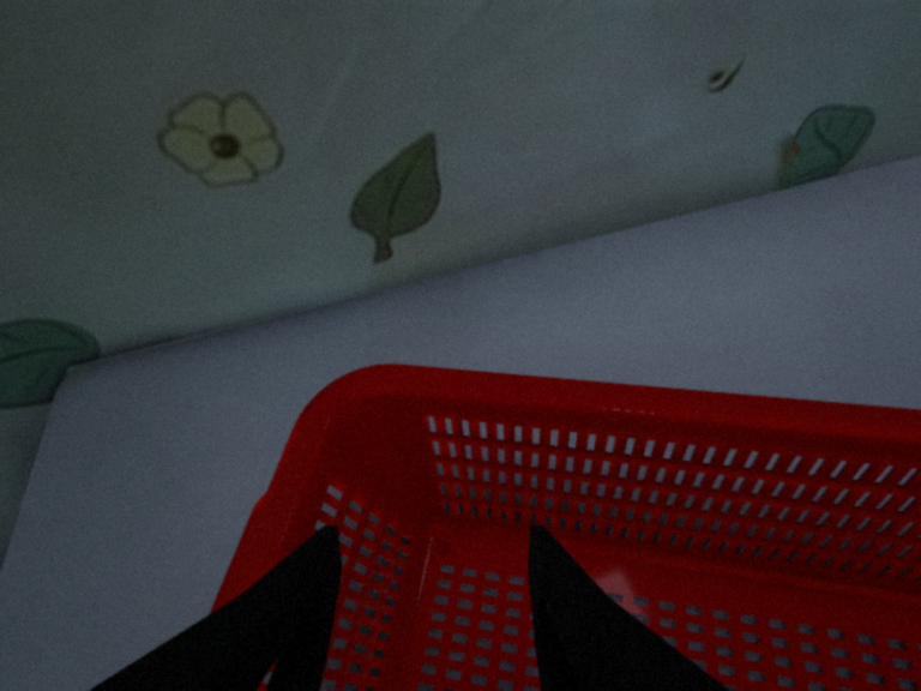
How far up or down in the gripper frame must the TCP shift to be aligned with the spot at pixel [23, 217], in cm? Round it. The spot at pixel [23, 217] is 5 cm up.
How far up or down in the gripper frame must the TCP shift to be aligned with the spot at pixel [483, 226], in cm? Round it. The spot at pixel [483, 226] is 3 cm up.
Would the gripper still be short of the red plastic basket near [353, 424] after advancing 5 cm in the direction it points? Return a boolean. True
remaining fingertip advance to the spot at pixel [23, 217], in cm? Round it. Something like 18 cm.
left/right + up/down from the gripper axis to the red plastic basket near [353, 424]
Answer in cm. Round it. The gripper should go 4 cm left and 2 cm down.
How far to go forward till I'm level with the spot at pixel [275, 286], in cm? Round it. About 25 cm along the axis.
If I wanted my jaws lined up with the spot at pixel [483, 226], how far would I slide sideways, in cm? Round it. Approximately 2 cm right.
